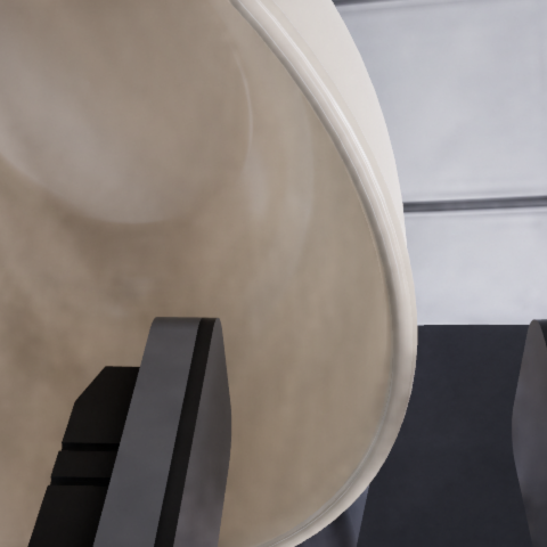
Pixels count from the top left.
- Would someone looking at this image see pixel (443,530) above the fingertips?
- No.
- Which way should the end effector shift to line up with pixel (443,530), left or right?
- Should be right.
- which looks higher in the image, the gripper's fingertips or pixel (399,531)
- The gripper's fingertips are higher in the image.
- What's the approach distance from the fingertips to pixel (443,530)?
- Around 155 millimeters to go.
